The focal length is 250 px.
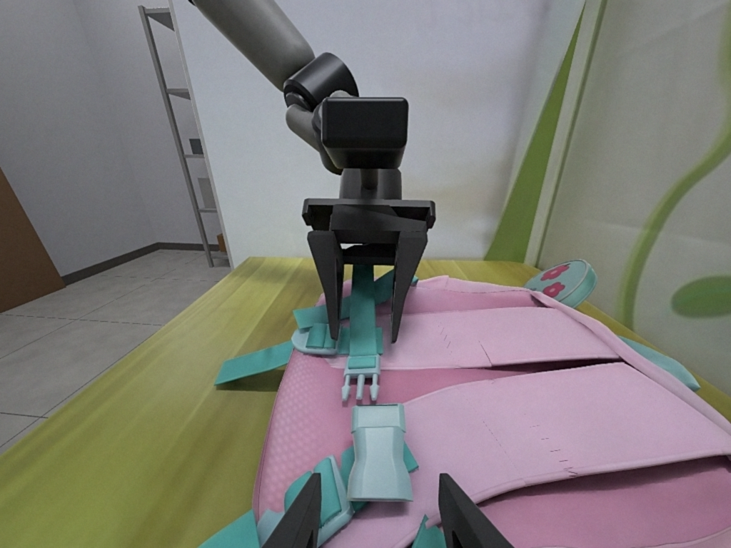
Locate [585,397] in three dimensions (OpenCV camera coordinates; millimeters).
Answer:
(135, 76, 155)

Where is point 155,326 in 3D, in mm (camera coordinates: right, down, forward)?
(-1270, 317, 1526)

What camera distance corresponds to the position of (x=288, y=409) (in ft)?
0.523

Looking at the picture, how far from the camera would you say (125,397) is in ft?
0.722

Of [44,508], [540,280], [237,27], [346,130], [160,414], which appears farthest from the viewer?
[540,280]

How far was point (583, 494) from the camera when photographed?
12.7 centimetres

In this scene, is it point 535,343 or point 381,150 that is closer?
point 381,150

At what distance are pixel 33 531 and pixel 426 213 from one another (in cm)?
30.6

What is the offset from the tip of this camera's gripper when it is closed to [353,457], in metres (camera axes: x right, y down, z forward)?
(-0.012, 0.016, 0.037)

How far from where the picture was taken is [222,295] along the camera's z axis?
1.257 feet

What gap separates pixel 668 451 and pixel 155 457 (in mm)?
304

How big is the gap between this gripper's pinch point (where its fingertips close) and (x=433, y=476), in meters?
0.039

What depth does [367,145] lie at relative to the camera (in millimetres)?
121

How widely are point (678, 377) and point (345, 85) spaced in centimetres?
38.6

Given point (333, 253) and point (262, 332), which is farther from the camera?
point (262, 332)

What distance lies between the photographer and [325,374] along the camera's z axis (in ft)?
0.615

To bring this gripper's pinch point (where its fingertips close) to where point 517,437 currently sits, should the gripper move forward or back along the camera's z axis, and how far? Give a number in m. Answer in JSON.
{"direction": "forward", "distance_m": 0.038}

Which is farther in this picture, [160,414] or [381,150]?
[160,414]

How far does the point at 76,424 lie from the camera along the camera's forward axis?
7.80 inches

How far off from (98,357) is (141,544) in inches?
67.33

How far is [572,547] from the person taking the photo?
110 millimetres

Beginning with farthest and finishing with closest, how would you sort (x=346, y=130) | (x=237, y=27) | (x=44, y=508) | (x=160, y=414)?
(x=237, y=27) > (x=160, y=414) > (x=44, y=508) > (x=346, y=130)

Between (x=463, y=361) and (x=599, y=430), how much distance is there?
0.076 m

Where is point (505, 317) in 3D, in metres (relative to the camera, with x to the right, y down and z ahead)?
(0.127, 0.039, 0.229)

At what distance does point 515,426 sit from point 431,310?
0.120 meters

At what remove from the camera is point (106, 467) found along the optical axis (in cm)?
17.0

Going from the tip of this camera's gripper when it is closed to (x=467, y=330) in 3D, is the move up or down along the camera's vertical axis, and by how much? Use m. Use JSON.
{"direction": "up", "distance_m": 0.032}
